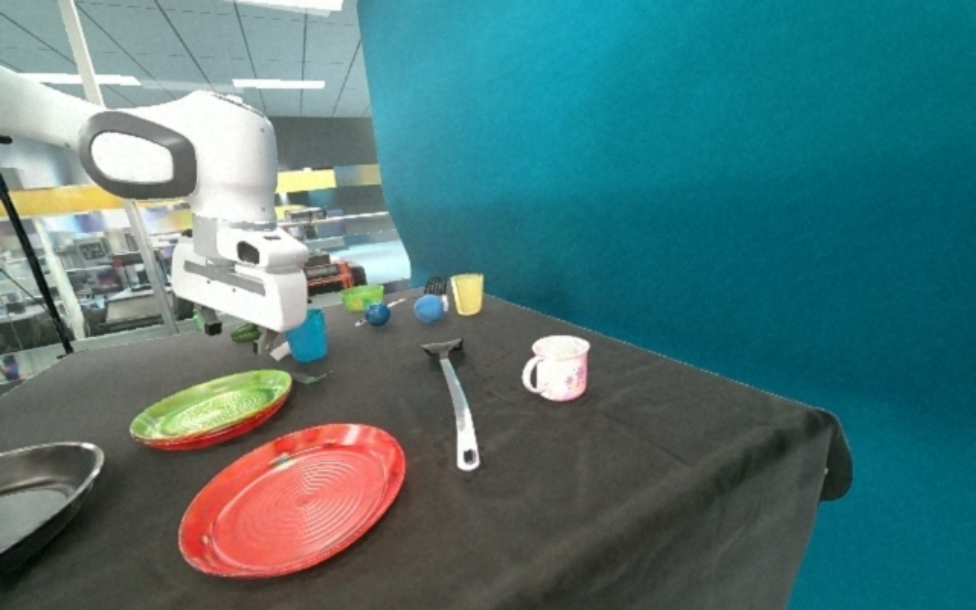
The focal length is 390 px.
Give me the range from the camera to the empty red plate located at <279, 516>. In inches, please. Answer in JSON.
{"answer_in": 13.9}
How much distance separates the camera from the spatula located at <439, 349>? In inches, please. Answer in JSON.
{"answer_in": 23.9}
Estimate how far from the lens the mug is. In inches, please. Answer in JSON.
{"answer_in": 19.3}
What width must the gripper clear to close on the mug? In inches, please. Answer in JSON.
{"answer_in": 3.1}
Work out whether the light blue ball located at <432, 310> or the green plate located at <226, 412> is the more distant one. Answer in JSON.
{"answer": "light blue ball"}
